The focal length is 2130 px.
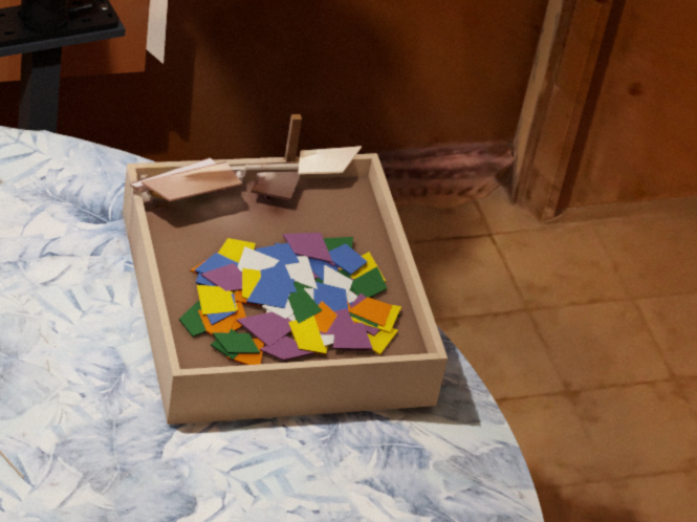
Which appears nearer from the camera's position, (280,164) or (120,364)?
(120,364)

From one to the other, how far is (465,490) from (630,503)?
3.501 ft

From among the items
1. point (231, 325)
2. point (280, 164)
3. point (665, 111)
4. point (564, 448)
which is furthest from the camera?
point (665, 111)

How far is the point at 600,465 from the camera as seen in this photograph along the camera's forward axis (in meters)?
3.495

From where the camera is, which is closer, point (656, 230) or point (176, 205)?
point (176, 205)

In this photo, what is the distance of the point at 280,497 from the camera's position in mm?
2373

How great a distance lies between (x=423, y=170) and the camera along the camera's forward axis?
3958 mm

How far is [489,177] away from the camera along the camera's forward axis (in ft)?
13.031

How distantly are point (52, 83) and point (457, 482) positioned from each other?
2.942 ft

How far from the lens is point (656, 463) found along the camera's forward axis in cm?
351.6

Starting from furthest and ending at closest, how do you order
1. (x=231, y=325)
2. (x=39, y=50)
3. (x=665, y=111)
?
1. (x=665, y=111)
2. (x=39, y=50)
3. (x=231, y=325)

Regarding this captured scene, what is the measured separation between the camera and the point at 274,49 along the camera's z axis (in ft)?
12.301

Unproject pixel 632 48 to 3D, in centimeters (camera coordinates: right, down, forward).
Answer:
(49.5, -37.0, 371.8)

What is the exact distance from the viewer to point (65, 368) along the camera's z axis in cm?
247.0

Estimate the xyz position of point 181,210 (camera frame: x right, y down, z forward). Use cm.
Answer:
(-20.5, -6.2, 261.7)

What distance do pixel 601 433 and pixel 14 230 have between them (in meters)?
1.284

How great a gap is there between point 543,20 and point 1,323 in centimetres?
165.3

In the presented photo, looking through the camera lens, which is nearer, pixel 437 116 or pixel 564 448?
pixel 564 448

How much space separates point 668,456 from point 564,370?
238 mm

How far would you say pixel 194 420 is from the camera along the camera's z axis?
2.432 meters

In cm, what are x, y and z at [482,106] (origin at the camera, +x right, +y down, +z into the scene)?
(25.1, -28.9, 399.0)

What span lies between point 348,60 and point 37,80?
0.982 meters

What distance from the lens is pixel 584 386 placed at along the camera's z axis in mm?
3624
